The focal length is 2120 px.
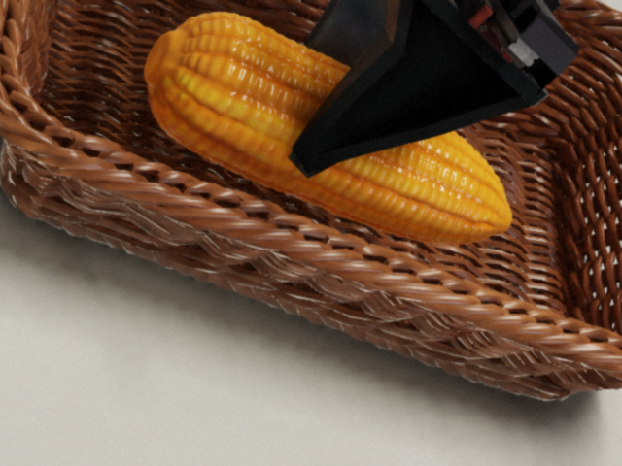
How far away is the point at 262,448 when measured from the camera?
698mm

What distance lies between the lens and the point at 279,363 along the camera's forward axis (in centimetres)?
72.6

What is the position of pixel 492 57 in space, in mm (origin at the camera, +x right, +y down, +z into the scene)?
(55, -53, 642)

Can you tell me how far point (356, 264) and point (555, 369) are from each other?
0.103m

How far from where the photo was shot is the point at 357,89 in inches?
26.19

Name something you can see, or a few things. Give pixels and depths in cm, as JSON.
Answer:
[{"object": "orange yellow corn", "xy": [224, 92], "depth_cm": 67.3}]

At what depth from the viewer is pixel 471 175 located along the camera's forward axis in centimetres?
70.6

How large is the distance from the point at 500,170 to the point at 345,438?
15.9 centimetres

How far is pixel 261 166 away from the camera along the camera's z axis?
68.8 cm

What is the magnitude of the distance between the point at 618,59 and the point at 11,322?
29.3cm

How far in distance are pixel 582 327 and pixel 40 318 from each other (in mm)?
181

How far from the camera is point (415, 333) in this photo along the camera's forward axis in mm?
742

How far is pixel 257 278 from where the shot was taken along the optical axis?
0.722 m

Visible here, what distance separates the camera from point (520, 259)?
805mm

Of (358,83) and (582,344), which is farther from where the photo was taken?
(582,344)

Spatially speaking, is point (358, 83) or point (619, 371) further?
point (619, 371)

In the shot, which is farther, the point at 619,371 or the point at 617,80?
the point at 617,80

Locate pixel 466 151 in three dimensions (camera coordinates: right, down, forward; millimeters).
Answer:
(52, -27, 709)
